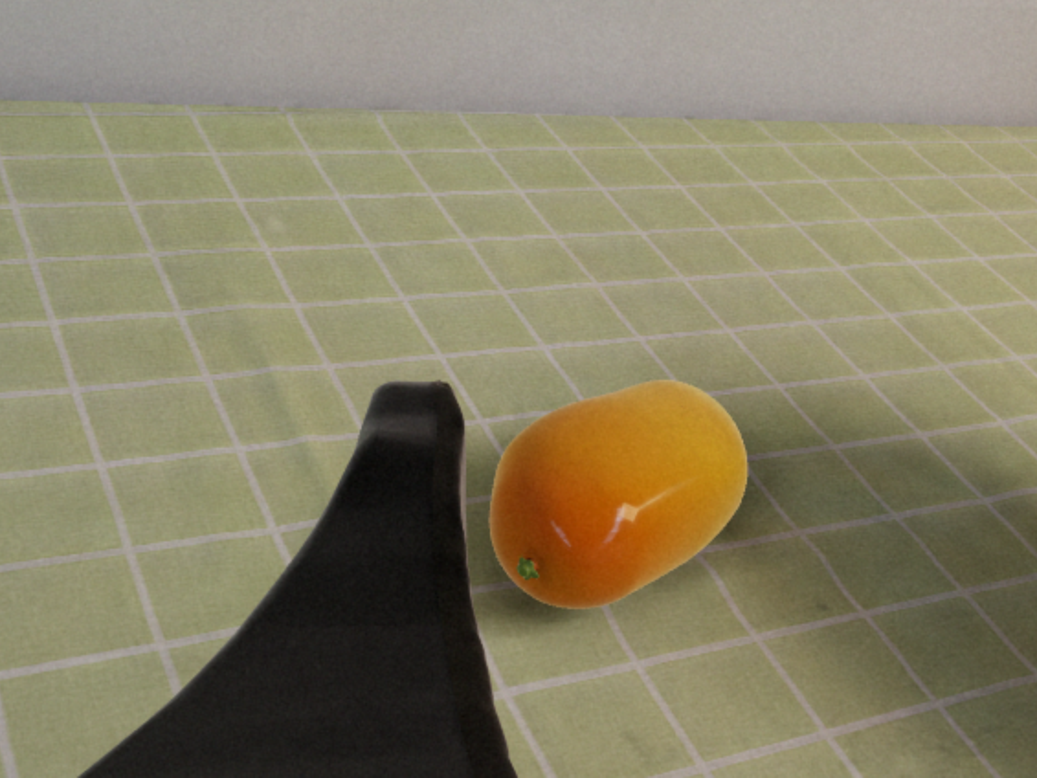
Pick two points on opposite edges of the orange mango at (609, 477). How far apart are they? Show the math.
Real size ≈ 6.2 cm
Opposite edges: (572, 403), (659, 577)
Size in the image = √((659 - 572)² + (577 - 403)²) = 195 px
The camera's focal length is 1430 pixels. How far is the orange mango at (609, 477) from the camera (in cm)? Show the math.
Depth = focal length · real size / size in the image = 1430 · 6.2 / 195 = 45.5 cm
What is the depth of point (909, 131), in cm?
86.8
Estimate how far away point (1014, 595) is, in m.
0.521
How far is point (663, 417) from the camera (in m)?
0.468
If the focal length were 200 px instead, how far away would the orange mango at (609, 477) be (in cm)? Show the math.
Depth = focal length · real size / size in the image = 200 · 6.2 / 195 = 6.4 cm
